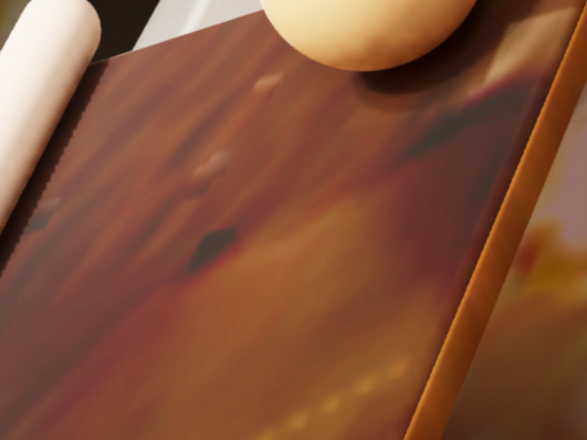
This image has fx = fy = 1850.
Input: Who's closer to the camera, the point at [30, 328] or the point at [562, 126]?
Output: the point at [562, 126]
Input: Check whether the distance from the camera to the white rod near [11, 143] exceeds 30 centimetres. Write 1 for yes and 0 for no.
Output: 1
Input: Tell me the distance between the camera and the point at [364, 136].
Output: about 36.6 centimetres
